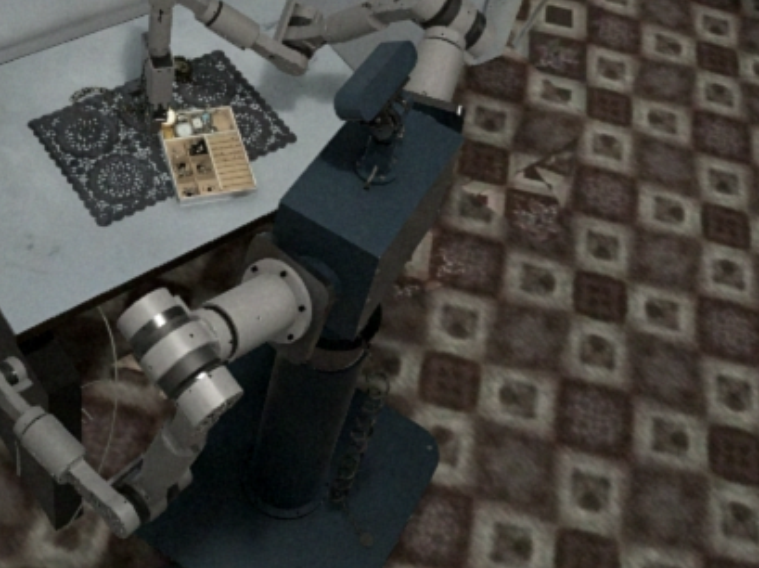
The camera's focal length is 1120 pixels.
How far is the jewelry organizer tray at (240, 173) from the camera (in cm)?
231.0
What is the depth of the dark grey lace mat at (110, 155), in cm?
222.9
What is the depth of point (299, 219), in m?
1.521
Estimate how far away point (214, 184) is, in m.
2.198
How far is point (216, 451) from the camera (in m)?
2.333
